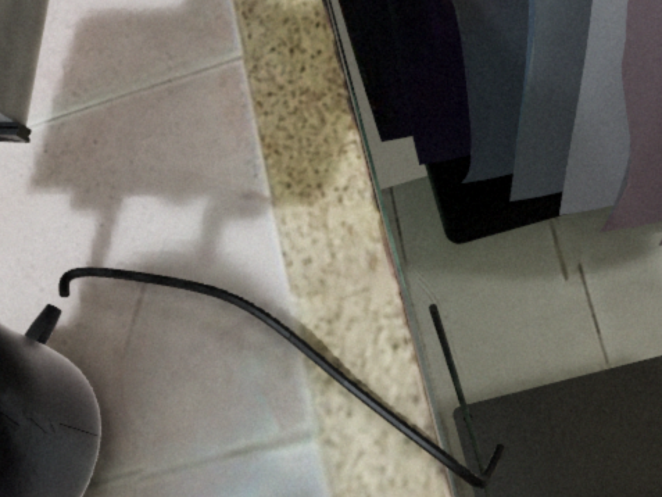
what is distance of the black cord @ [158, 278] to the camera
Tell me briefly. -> 15.1 inches or so.
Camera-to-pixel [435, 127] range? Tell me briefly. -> 44.3 inches, roughly.
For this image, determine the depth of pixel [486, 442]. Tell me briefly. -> Somewhere near 35.4 inches.
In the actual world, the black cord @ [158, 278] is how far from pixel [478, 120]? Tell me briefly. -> approx 29.3 inches
